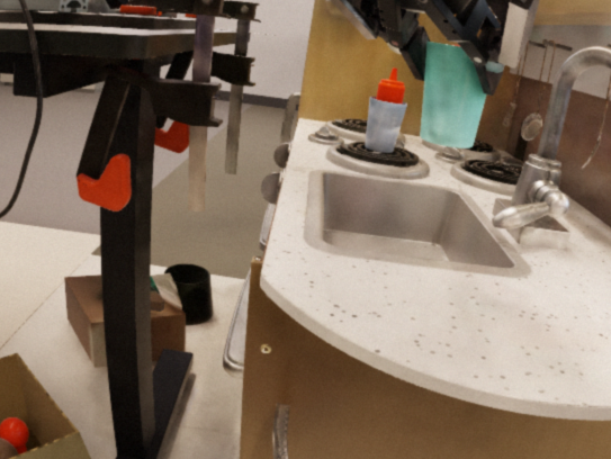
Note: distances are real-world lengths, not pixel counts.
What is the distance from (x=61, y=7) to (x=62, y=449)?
0.557 meters

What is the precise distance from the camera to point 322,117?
37.94 inches

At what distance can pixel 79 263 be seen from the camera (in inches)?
60.59

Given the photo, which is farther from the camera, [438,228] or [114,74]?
[438,228]

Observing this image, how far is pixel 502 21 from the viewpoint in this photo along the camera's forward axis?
0.260 metres

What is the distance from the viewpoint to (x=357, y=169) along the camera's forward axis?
2.123 ft

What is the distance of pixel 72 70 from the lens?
1.493ft

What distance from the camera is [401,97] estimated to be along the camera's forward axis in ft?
2.191

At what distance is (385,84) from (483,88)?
34.0 centimetres

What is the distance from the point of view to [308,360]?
42.2 cm

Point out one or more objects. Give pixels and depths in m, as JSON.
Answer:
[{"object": "turquoise cup", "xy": [443, 78], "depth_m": 0.336}, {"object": "sink basin", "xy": [333, 225], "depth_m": 0.638}, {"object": "faucet handle", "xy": [544, 204], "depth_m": 0.461}]

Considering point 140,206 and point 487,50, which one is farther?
point 140,206

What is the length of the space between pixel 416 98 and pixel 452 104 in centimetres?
63.4

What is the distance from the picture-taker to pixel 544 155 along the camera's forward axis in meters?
0.488

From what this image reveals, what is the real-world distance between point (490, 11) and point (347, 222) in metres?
0.369

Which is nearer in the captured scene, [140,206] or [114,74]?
[114,74]

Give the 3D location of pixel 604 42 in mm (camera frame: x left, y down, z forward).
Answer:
(-362, -232, 582)

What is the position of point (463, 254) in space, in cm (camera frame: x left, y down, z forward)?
(-16.2, 2.6, 55.5)
